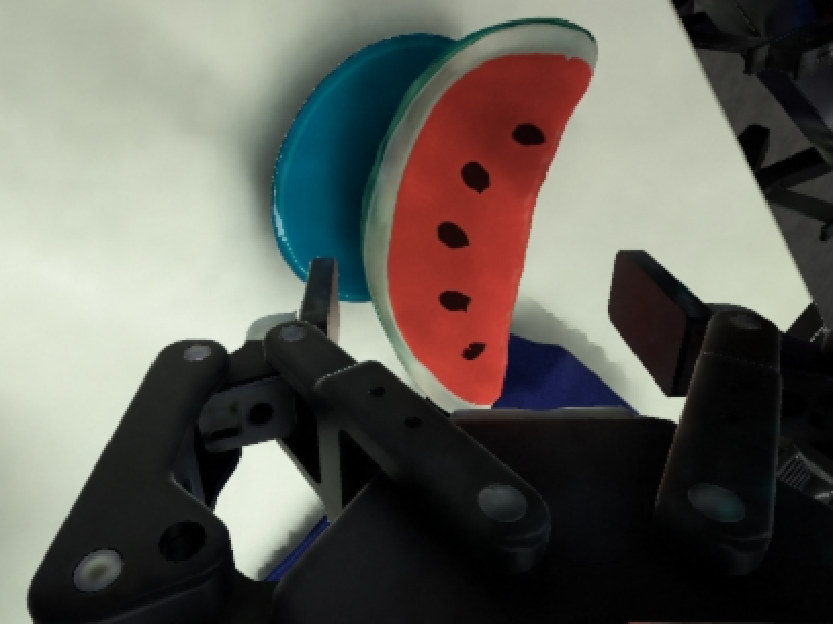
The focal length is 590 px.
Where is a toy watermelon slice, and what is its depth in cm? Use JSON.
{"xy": [459, 252], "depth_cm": 17.8}
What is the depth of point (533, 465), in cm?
8.7
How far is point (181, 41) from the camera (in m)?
0.17
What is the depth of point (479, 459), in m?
0.08
